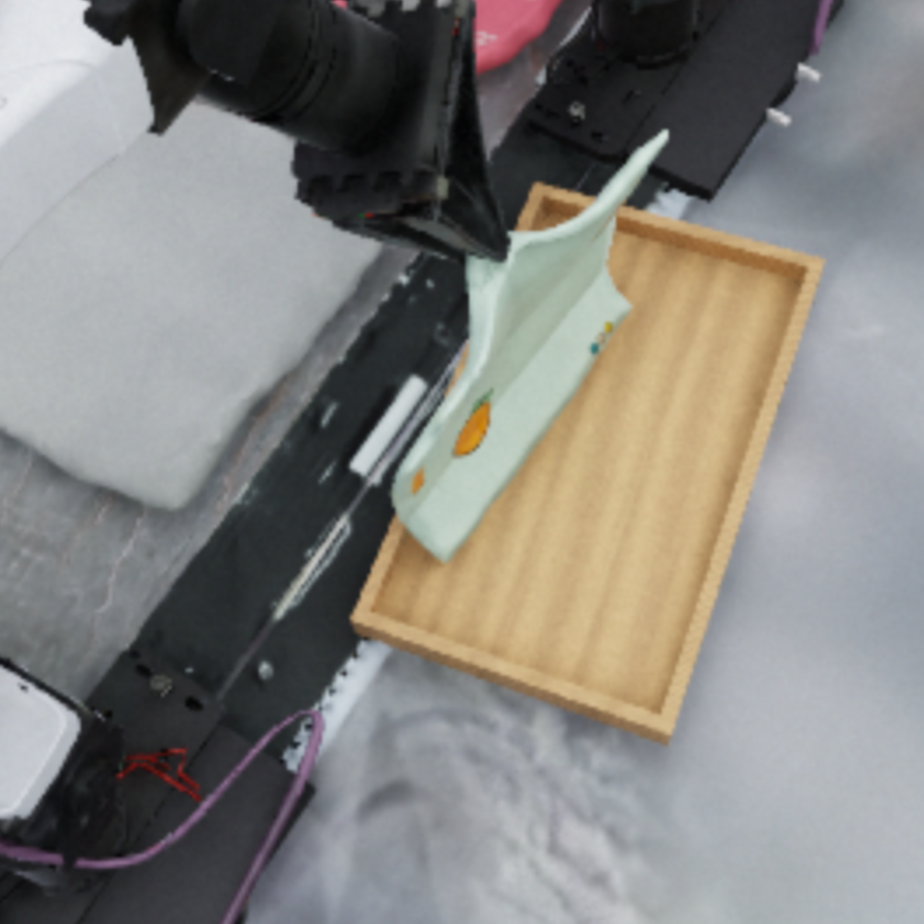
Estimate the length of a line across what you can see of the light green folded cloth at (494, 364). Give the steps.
Real size ≈ 21.7 cm
Opposite edges: (398, 514), (630, 157)
Size in pixels = √((630 - 398)² + (514 - 157)²) = 426 px
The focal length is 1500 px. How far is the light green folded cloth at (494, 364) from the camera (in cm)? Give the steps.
Distance from the camera = focal length · real size / size in pixels = 1500 · 21.7 / 426 = 76.4 cm
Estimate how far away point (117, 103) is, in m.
0.482
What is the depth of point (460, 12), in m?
0.630
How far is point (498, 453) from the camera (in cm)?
84.9
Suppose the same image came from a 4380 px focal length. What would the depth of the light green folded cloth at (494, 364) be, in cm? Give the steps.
Distance from the camera = focal length · real size / size in pixels = 4380 · 21.7 / 426 = 223.1 cm
